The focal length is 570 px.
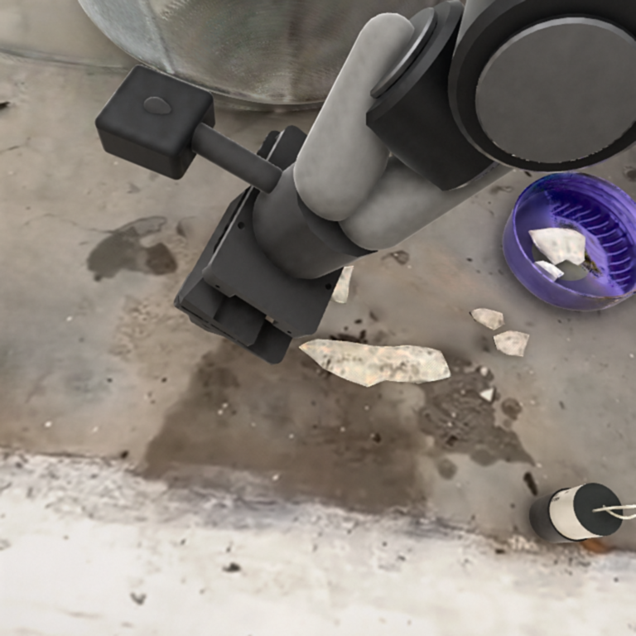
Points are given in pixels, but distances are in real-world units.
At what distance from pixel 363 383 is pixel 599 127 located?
24.3 cm

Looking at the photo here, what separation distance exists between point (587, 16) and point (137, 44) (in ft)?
1.27

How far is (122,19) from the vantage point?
42.3 cm

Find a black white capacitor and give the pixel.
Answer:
(570, 513)

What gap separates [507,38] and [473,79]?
0.050ft

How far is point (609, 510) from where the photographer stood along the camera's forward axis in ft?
0.99

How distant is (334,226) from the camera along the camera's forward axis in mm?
262

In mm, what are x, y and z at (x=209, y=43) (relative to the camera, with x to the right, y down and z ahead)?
(-76, -192, 403)

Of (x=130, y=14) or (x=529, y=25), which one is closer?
(x=529, y=25)

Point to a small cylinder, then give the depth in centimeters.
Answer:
(546, 526), 33.5 centimeters

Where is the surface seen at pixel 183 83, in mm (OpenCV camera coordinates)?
(-63, -111, 271)

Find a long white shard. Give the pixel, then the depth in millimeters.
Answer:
(392,368), 387 millimeters

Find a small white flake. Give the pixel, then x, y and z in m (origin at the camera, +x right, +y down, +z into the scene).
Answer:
(484, 314), at (0.119, -0.003, 0.411)

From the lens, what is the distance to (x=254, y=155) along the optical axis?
0.897ft

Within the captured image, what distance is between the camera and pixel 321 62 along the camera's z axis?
0.42m

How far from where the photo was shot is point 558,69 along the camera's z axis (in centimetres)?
15.7

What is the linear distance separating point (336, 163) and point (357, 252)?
0.150 feet

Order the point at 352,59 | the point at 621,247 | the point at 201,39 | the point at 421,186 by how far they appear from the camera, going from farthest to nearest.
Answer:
1. the point at 621,247
2. the point at 201,39
3. the point at 421,186
4. the point at 352,59

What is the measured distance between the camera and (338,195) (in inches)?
9.55

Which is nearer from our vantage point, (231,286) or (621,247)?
(231,286)

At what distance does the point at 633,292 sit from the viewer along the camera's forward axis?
391mm
